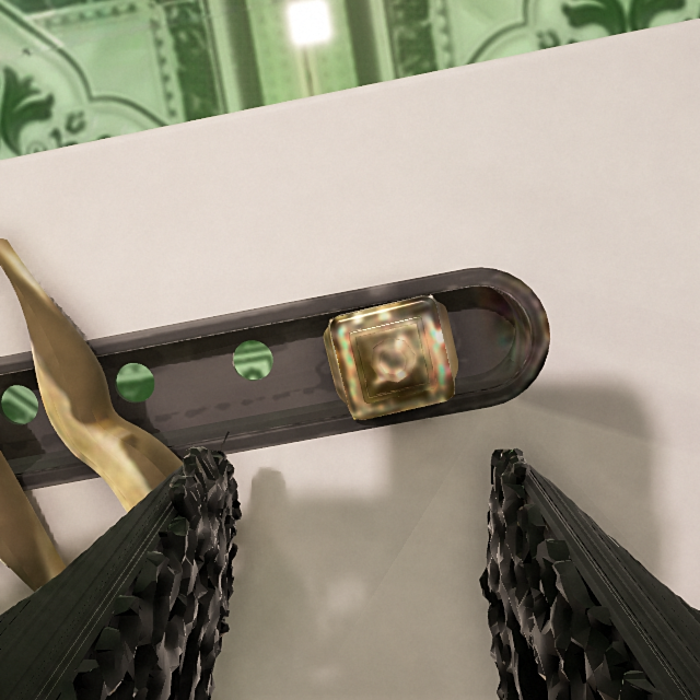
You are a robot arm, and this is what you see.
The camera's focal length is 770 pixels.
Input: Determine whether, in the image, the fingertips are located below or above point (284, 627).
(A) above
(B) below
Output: A
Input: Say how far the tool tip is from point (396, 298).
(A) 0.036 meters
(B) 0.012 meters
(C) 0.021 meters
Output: A
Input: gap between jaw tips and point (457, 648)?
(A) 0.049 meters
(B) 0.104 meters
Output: A
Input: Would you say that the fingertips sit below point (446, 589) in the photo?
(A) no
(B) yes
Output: A
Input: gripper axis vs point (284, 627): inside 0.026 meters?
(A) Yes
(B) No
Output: B
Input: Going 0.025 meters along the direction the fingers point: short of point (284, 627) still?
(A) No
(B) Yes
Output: A
